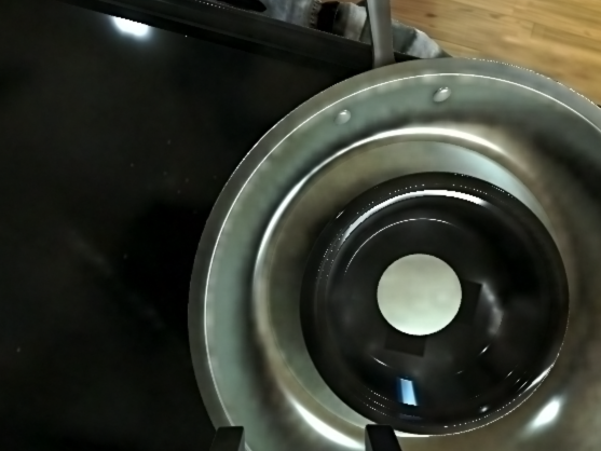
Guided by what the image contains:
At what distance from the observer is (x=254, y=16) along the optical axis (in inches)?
8.99

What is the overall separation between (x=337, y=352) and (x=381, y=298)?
0.05 meters

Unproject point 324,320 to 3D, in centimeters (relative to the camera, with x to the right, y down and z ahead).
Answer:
(1.6, 6.3, 22.4)

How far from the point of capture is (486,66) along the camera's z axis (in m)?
0.19

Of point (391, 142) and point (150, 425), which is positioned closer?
point (391, 142)

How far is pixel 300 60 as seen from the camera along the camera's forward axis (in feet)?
0.80

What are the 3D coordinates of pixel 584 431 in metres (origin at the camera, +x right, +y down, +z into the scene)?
(0.198, 0.142, 0.241)

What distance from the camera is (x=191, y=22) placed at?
23.0 centimetres

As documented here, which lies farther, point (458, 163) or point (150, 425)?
point (150, 425)

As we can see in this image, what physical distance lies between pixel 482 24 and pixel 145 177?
139.7cm

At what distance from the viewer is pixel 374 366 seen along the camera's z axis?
0.25 m

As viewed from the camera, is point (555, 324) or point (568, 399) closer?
point (555, 324)

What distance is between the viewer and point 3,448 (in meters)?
0.26

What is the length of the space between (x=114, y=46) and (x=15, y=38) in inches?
2.93

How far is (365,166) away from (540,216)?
0.464ft

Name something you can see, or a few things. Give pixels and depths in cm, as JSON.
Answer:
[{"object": "drip pan", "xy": [504, 349], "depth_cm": 24.4}]

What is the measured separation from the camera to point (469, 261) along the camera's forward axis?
0.25m

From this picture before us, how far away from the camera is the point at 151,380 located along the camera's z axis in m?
0.27
